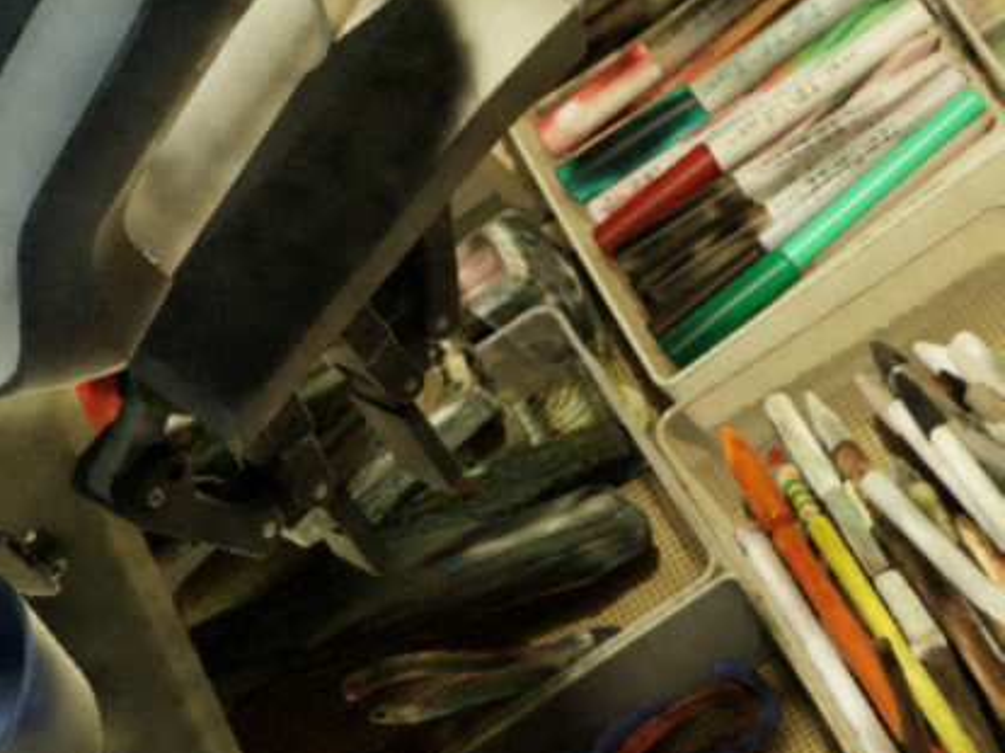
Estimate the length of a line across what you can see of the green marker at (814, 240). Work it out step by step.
Physical size ≈ 13.7 cm
Endpoints: (669, 360), (983, 101)
Size in the image = √((983 - 669)² + (360 - 101)²) = 407 px
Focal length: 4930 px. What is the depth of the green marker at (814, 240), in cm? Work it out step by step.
Depth = focal length · physical size / size in the image = 4930 · 13.7 / 407 = 165.9 cm
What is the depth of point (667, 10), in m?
1.770
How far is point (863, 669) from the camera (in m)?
1.546
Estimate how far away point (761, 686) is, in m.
1.595
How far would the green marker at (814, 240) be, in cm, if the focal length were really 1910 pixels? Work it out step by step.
Depth = focal length · physical size / size in the image = 1910 · 13.7 / 407 = 64.3 cm
